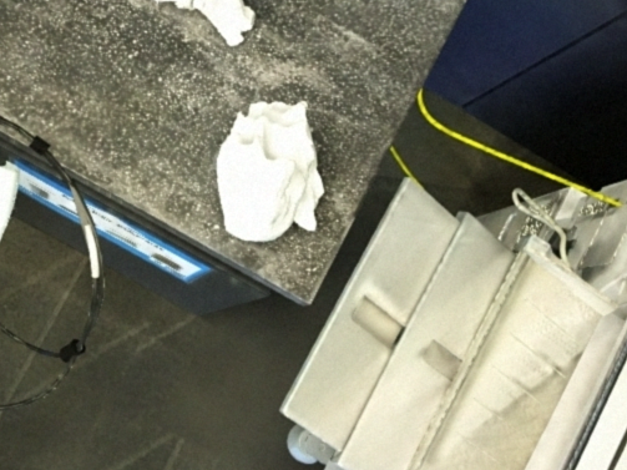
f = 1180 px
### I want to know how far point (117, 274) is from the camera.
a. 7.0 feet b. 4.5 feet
a

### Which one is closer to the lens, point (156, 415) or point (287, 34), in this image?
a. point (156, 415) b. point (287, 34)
b

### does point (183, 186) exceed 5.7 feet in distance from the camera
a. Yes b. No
b

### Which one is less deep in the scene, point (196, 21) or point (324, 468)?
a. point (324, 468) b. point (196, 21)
b

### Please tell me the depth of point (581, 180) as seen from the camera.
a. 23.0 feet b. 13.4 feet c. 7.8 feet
c

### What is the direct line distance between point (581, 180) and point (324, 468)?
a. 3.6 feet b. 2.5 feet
b

